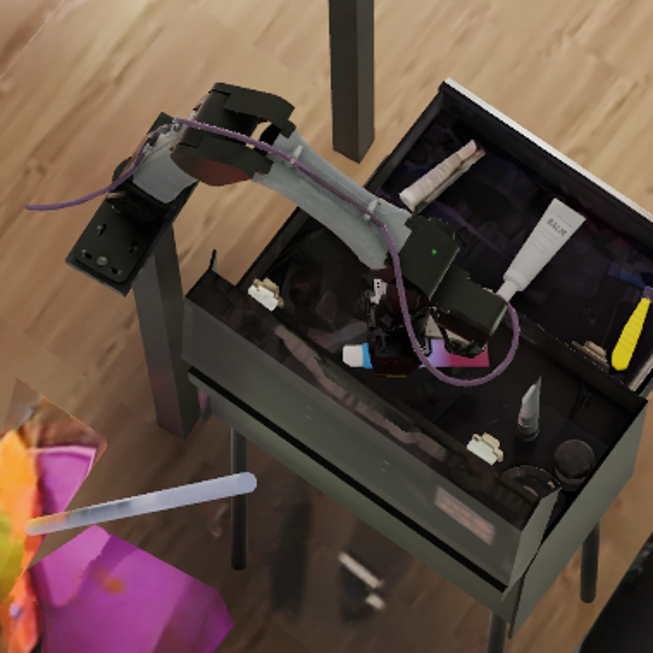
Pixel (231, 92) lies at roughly 4.2 m from the camera.
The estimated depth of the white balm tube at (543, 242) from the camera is 4.6 m.
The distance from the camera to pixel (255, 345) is 4.2 m.
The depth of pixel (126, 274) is 4.5 m.
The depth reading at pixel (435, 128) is 4.7 m.
